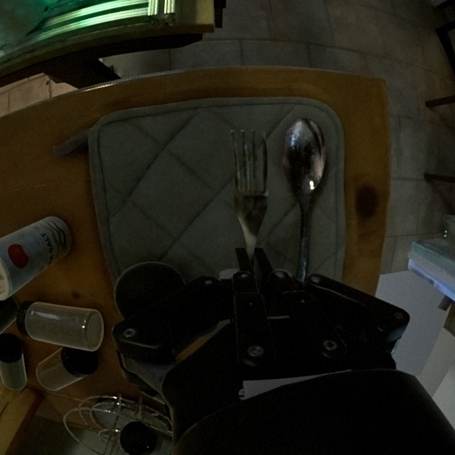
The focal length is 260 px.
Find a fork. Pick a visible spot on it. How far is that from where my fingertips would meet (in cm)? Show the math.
Where the fingertips would meet: pixel (247, 262), depth ≈ 17.3 cm
Fork: pixel (244, 210), depth ≈ 16.0 cm
Ahead = object depth - fingertip depth = 16.0 - 17.3 = -1.3 cm
Right of the fingertips ≈ -0.4 cm
Down from the fingertips ≈ -3.5 cm
Distance = √(ahead² + right² + down²) = √((-1.3)² + (-0.4)² + (-3.5)²) = 3.8 cm
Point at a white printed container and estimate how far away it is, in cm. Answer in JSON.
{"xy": [45, 247], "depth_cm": 17.7}
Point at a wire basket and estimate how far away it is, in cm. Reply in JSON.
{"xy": [122, 411], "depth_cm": 27.8}
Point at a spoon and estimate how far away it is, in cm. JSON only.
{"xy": [297, 161], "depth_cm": 18.5}
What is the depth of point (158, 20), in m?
0.264
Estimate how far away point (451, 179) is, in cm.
78.5
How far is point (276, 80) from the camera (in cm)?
17.7
